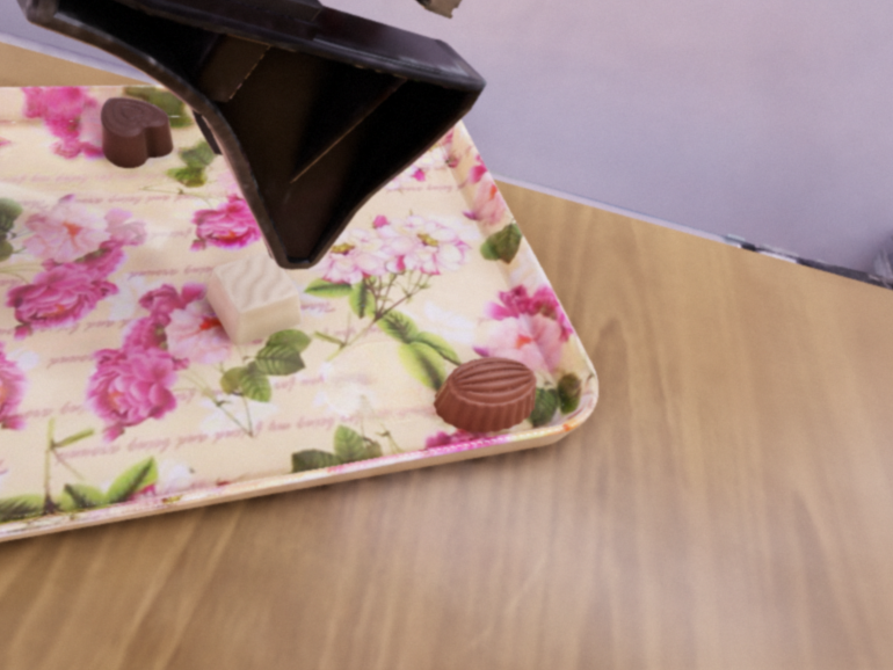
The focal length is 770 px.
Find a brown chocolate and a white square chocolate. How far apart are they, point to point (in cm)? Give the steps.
Brown chocolate: pixel (496, 405), depth: about 26.2 cm
White square chocolate: pixel (240, 293), depth: about 27.4 cm
Difference in the image plane: about 9.7 cm
Depth difference = 27.4 - 26.2 = 1.2 cm
Total distance = sqrt(difference in the image plane^2 + depth difference^2) = sqrt(9.7^2 + 1.2^2) = 9.8 cm
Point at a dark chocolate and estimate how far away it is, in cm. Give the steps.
Location: (132, 138)
Edge pixels: (137, 99), (137, 166)
Span in the image = 166 - 99 = 67 px
Physical span: about 3.1 cm
Depth = focal length * physical span / span in the image = 770 * 3.1 / 67 = 35.6 cm
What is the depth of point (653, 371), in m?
0.311
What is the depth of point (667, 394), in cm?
30.3
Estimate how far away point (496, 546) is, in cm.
24.4
